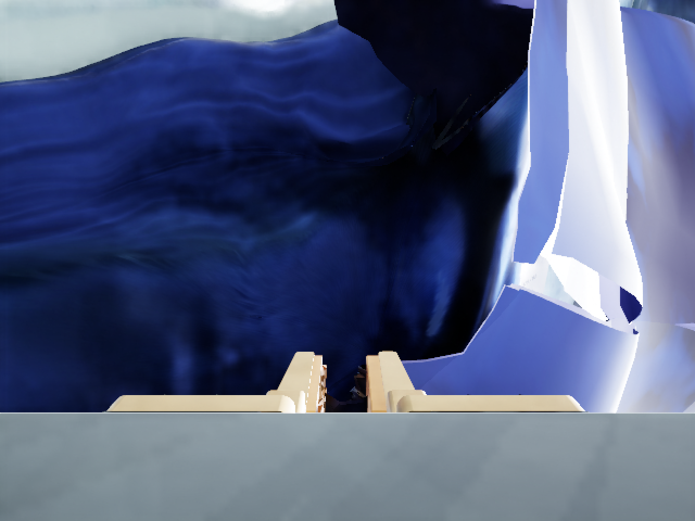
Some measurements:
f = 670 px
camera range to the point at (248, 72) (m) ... 0.304
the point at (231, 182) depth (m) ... 0.272
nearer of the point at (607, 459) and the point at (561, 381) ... point at (607, 459)
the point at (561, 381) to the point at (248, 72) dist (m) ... 0.193
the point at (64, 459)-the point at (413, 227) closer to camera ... point at (64, 459)
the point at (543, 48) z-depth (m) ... 0.190
